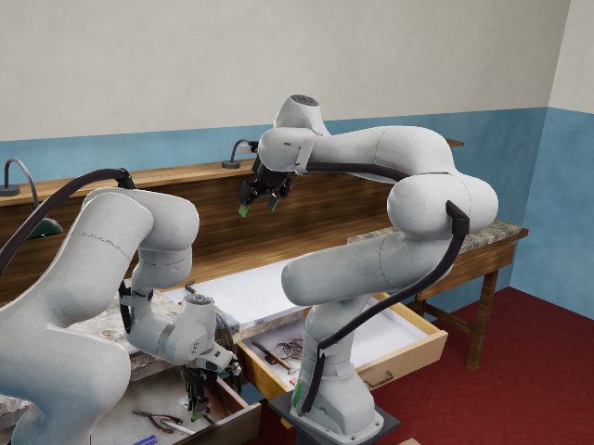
Behind the dark red handled pliers seen at (170, 431), at a greater camera distance, sits the surface at (489, 410), by 1.39 m.
The dark red handled pliers seen at (170, 431) and the surface at (277, 223) sit about 1.14 m from each other.
From the look of it, the hammer seen at (290, 369) is 1.75 m from the camera.
